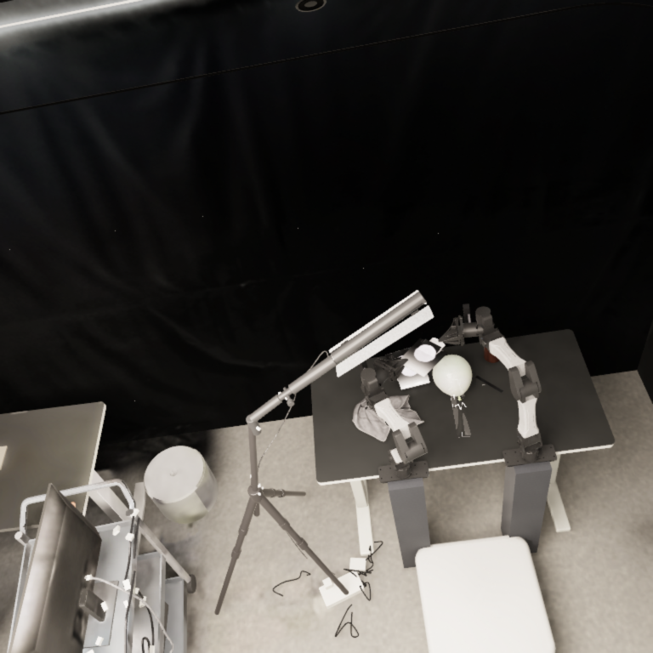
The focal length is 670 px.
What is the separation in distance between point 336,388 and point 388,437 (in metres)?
0.353

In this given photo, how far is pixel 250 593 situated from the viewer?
3.300 metres

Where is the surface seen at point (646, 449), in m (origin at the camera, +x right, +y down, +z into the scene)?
(1.655, 0.635, 3.455)

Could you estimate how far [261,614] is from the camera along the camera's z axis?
3.227m

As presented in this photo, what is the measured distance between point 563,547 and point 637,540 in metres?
0.344

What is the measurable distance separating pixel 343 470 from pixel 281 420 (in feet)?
4.097

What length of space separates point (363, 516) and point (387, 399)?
118.1 cm

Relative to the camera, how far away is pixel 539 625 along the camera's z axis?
279.3cm

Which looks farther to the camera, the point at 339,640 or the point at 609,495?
the point at 609,495

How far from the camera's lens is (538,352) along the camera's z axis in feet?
9.716

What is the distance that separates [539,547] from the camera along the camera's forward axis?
10.555 feet

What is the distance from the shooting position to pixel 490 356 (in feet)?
9.626

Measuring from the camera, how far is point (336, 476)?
272.5 cm

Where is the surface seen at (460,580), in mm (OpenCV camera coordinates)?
(594, 1126, 2964)

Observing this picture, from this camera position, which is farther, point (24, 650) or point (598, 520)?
point (598, 520)

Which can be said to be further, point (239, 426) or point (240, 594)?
point (239, 426)

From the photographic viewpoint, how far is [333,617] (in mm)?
3162
